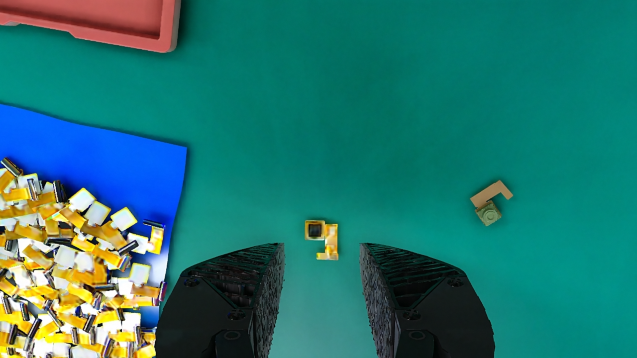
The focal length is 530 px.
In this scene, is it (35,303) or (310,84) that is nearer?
(310,84)

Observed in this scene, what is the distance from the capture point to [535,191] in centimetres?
22.5

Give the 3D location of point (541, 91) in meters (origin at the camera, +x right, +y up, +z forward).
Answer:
(0.090, 0.036, 0.214)

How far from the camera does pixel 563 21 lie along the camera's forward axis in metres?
0.207

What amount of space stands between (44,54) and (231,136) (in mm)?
80

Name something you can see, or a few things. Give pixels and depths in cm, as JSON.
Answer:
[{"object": "small component", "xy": [492, 214], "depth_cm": 22.1}]

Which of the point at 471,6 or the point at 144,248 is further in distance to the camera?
the point at 144,248

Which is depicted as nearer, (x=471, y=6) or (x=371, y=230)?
(x=471, y=6)

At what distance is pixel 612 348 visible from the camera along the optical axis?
245 mm

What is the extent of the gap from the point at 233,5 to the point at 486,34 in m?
0.100

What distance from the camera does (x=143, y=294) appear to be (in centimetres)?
23.2

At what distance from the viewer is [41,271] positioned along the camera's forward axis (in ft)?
0.752

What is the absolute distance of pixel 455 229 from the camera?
0.754 feet

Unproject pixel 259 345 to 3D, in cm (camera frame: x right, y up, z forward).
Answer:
(-1.6, -4.5, 14.3)

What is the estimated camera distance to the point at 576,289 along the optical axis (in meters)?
0.237

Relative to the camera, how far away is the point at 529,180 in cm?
22.4

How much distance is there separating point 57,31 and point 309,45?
9.9 centimetres

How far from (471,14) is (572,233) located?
0.342 ft
